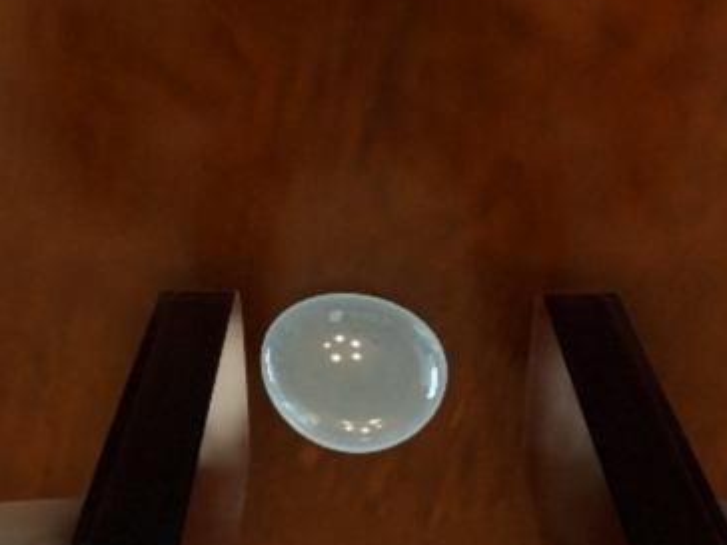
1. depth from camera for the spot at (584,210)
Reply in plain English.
The depth is 9.8cm.
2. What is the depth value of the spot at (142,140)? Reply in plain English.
Estimated at 9.3cm.
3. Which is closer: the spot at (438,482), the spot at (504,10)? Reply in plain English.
Going with the spot at (504,10).
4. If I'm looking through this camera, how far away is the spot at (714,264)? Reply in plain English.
About 10.1cm from the camera.
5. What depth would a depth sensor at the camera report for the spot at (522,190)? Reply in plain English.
9.7cm from the camera.
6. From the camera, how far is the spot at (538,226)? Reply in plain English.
I'd estimate 9.8cm.
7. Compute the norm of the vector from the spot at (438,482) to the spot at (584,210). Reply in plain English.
3.7cm
